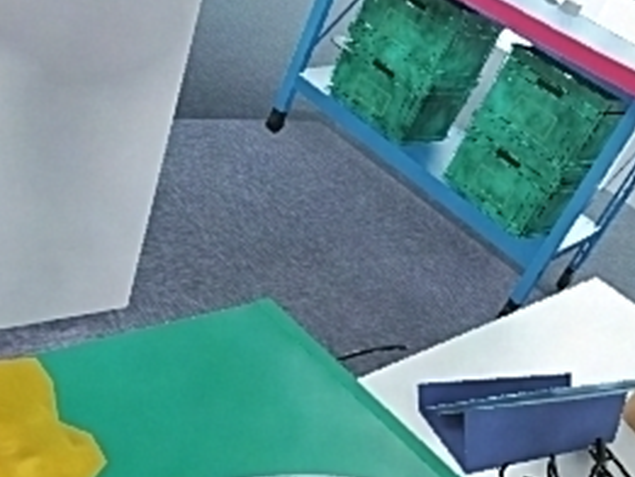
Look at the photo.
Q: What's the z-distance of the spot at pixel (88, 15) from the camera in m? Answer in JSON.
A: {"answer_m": 1.44}
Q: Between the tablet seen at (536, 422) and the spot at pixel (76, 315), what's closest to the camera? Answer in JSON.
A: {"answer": "tablet seen at (536, 422)"}
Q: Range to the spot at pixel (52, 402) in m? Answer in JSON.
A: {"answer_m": 0.58}
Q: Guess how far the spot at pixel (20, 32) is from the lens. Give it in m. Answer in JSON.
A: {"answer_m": 1.37}
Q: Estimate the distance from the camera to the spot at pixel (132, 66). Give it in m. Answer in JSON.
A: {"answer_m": 1.56}
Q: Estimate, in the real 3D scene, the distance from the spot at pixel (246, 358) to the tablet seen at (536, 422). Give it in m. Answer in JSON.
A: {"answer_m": 0.27}
